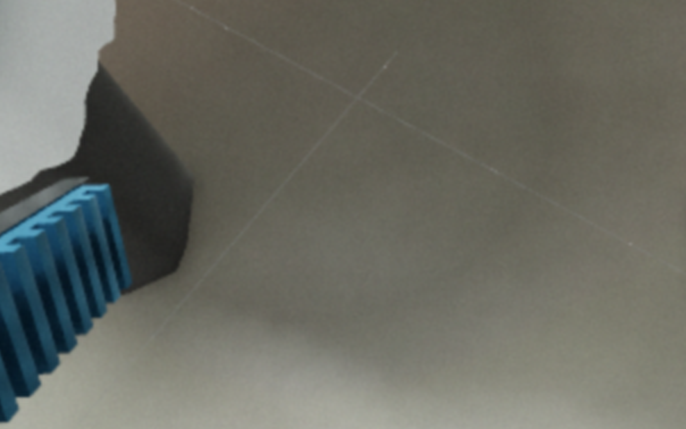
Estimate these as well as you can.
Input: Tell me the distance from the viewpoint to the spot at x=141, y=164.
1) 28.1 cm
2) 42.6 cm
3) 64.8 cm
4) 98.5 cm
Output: 3)
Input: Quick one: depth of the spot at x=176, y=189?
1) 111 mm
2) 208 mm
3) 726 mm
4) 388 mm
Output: 3)
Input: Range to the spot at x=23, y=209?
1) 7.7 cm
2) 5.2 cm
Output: 1)
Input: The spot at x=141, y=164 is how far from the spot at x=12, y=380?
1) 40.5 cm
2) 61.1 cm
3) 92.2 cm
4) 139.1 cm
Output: 2)
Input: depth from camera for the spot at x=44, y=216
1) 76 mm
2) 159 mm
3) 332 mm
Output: 1)
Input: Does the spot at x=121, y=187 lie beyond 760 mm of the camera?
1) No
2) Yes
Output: 1)
